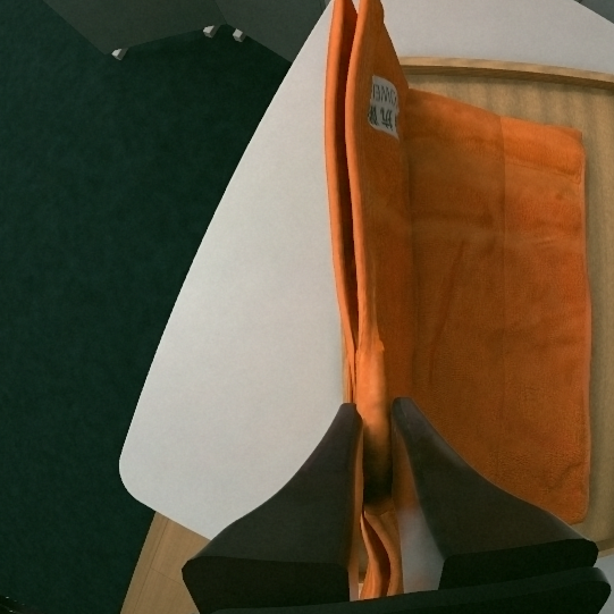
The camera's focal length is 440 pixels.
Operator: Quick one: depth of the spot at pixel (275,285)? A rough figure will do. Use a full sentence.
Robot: Measured from the camera, the spot at pixel (275,285) is 34 centimetres away.
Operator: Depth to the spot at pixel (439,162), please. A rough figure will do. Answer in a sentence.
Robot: The distance from the camera to the spot at pixel (439,162) comes out to 28 centimetres.
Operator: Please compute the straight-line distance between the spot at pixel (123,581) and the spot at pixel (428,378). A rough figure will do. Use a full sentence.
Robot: The actual distance between the spot at pixel (123,581) and the spot at pixel (428,378) is close to 146 centimetres.
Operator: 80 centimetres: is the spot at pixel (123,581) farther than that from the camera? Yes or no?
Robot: yes
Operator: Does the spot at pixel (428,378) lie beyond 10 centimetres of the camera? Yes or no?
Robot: yes
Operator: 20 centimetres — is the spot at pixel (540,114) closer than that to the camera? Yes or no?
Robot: no
